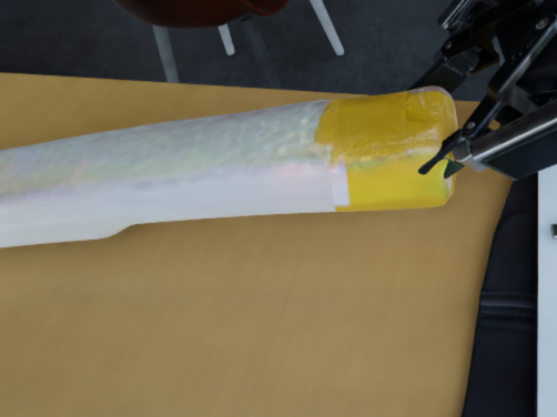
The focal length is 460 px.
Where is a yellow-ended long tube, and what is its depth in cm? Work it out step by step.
Position in the image: (49, 193)
Edges: (211, 116), (220, 217)
Size in pixels = sqrt((220 - 211)^2 + (217 - 116)^2) = 101 px
True size ≈ 6.9 cm
Depth = focal length * true size / size in pixels = 460 * 6.9 / 101 = 31.4 cm
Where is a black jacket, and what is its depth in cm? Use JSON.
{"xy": [512, 292], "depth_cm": 30.5}
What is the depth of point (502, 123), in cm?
25.1
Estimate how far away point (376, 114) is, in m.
0.281
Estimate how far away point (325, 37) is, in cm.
176.3
